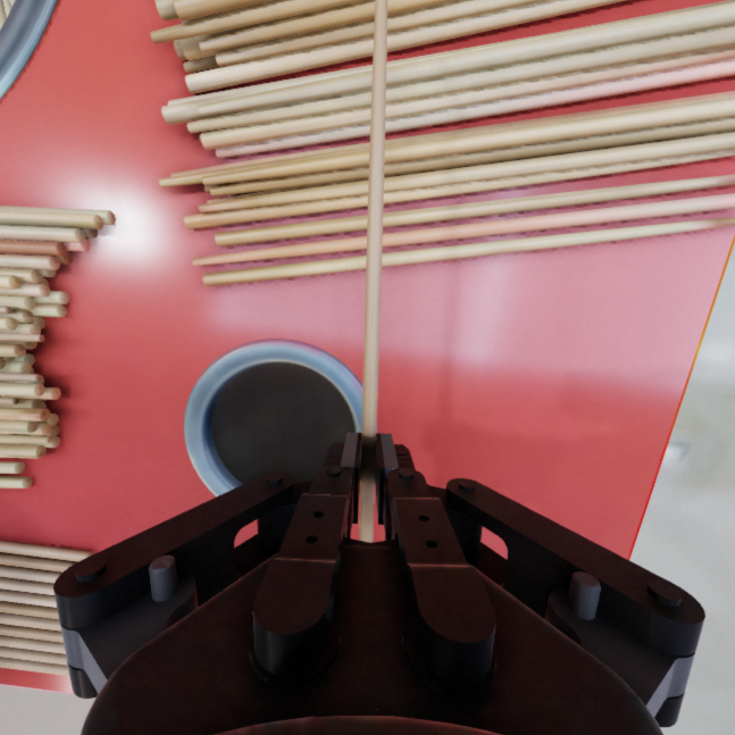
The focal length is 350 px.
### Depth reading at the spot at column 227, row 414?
223 mm

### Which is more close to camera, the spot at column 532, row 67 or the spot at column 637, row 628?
the spot at column 637, row 628

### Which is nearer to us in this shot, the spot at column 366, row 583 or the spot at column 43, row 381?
the spot at column 366, row 583

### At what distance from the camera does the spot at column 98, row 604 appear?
64 mm

